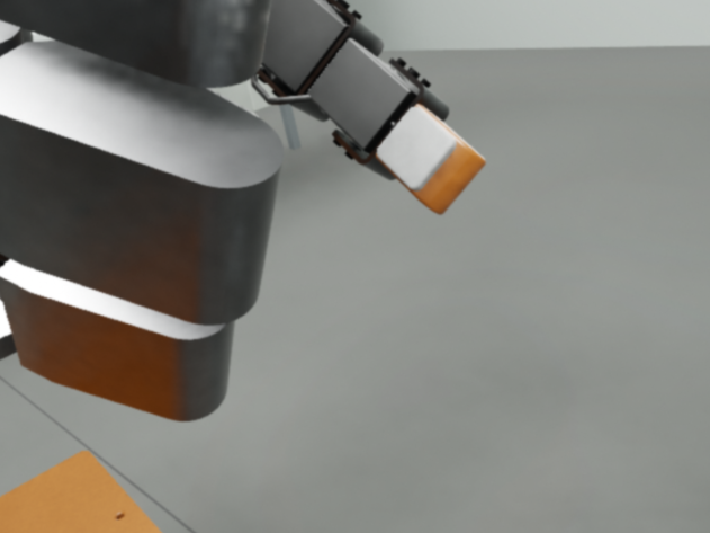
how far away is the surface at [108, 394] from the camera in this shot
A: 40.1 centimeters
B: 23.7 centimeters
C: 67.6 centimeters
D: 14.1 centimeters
D
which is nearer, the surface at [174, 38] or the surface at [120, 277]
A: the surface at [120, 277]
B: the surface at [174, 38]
B
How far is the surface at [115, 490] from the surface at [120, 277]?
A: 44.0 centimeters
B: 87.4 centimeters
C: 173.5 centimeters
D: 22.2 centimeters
B
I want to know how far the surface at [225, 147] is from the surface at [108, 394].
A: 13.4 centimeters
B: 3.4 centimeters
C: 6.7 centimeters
C
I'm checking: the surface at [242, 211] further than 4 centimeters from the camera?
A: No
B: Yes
B
